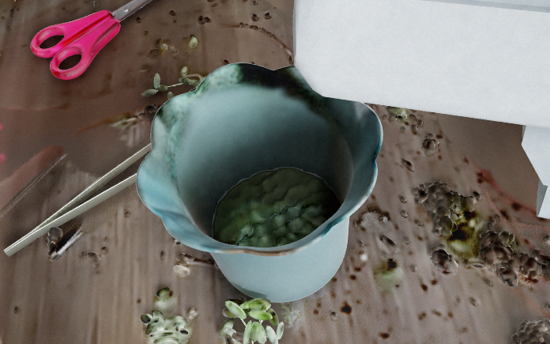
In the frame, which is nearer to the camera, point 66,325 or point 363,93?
point 363,93

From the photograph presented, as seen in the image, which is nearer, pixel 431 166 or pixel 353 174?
pixel 353 174

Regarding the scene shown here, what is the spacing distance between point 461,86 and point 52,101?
0.38 metres

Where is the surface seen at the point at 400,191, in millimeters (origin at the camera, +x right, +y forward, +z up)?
(78, 427, -12)

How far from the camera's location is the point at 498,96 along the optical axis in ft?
0.63

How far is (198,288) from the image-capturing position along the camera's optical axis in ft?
1.33

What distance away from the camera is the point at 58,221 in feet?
1.44

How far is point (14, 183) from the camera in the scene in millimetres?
466

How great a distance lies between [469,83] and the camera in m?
0.19

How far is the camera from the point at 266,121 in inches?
15.83

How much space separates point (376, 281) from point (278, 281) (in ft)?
0.21

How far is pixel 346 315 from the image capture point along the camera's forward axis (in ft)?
1.27

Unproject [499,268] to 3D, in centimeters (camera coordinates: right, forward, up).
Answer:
(12.7, 39.1, -5.5)

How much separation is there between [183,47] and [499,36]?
1.209ft

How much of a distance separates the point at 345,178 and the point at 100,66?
23.6cm

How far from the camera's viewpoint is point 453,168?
1.416ft

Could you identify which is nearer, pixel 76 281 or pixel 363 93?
pixel 363 93

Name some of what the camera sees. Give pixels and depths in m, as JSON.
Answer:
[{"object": "teal pot", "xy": [242, 190], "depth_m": 0.429}, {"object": "pink handled scissors", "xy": [84, 30], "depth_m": 0.533}, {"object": "tweezers", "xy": [66, 215], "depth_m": 0.438}]
